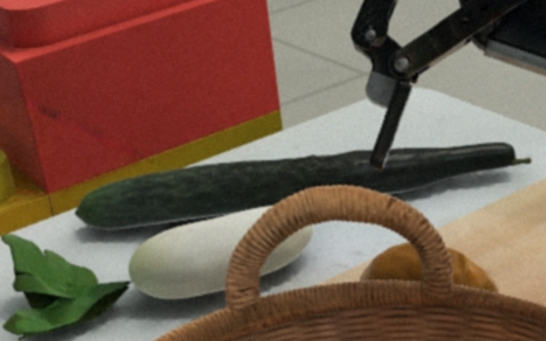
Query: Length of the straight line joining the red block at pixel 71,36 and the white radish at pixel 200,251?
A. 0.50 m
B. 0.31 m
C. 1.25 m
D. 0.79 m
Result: A
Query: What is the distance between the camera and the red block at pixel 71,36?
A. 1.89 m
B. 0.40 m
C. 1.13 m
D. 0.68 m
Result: C
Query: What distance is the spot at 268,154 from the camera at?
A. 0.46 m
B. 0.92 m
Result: B
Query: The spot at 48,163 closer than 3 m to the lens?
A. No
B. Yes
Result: B
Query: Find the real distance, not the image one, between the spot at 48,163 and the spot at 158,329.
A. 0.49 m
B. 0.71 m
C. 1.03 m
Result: A
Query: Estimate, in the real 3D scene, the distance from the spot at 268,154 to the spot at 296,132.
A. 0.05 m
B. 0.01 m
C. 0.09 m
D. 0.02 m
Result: A
